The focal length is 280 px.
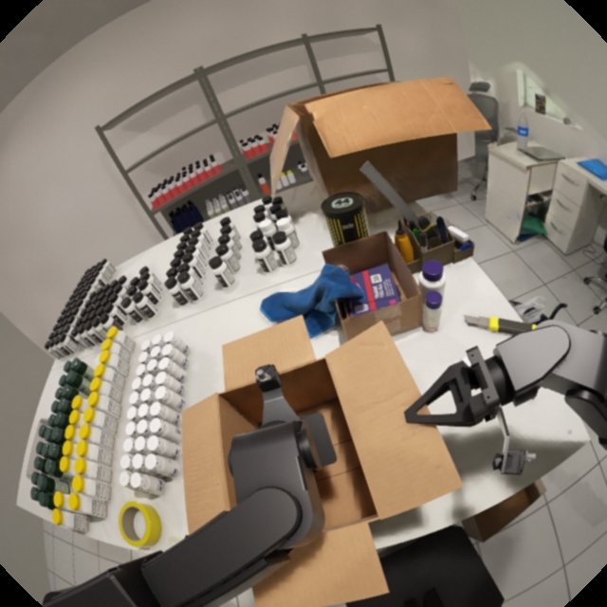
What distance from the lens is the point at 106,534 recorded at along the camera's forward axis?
1.241ft

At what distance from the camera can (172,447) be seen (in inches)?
18.98

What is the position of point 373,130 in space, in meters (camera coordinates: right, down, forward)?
(0.166, -0.413, 0.554)

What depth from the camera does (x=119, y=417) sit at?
0.609 meters

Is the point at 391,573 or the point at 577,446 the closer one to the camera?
the point at 577,446

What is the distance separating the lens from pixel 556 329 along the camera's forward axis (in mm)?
192

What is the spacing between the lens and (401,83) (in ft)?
1.938

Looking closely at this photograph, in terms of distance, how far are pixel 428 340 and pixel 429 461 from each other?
0.322 m

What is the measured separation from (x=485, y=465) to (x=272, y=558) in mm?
381

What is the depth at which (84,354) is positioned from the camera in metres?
0.876

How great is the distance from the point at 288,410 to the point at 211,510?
190mm

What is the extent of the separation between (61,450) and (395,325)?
3.133 ft

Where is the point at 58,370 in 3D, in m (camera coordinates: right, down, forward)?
(-1.115, 0.304, 0.877)

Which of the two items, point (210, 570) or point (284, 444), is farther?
point (284, 444)

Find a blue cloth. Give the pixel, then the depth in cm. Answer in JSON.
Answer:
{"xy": [339, 285], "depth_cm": 55.6}

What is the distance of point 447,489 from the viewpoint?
0.210 meters

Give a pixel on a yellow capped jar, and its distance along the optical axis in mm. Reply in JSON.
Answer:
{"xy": [101, 474], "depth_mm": 461}

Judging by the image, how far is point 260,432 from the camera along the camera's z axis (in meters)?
0.221

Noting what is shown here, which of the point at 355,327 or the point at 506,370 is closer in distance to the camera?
the point at 506,370
